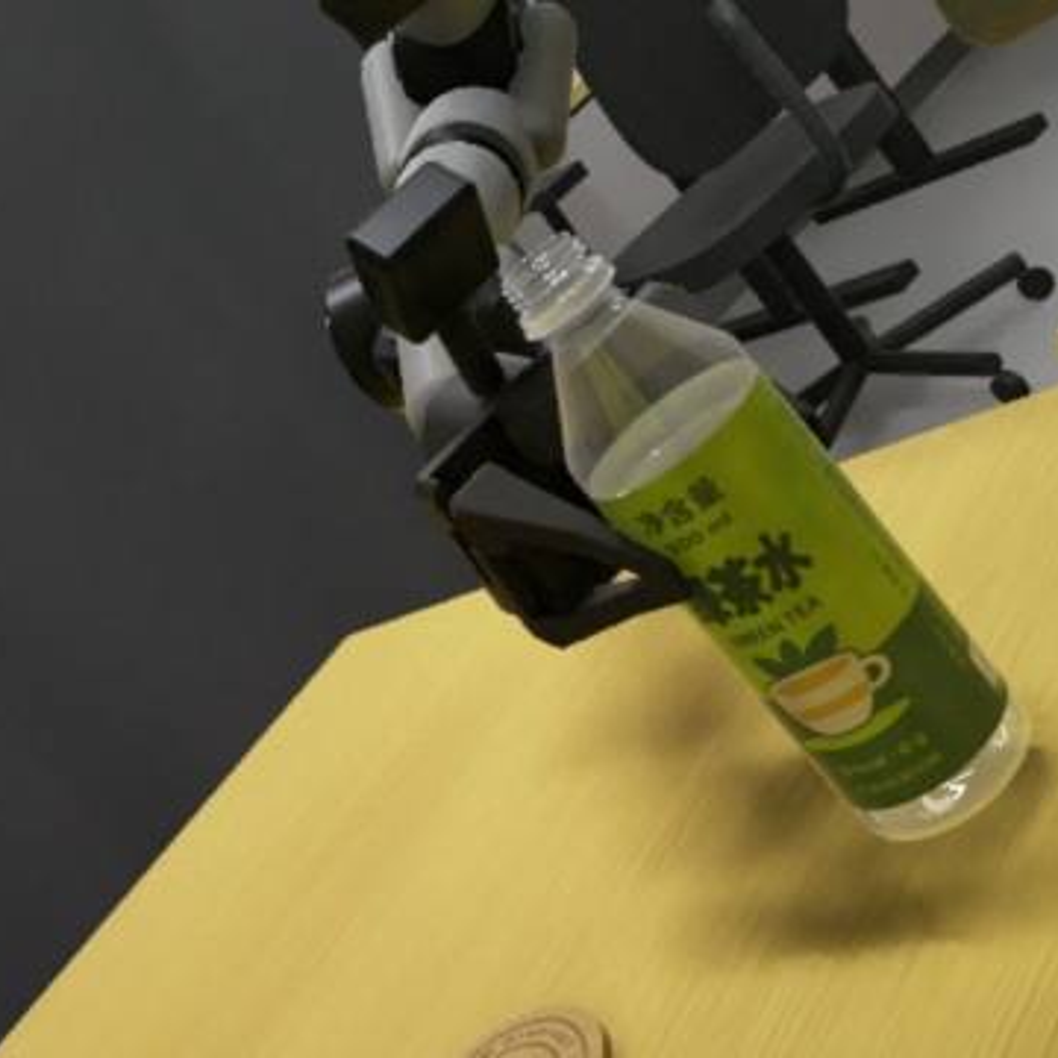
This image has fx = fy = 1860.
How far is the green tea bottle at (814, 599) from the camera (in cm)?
56.1
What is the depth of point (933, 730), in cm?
55.6
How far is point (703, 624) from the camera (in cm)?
55.9
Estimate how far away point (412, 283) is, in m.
0.57
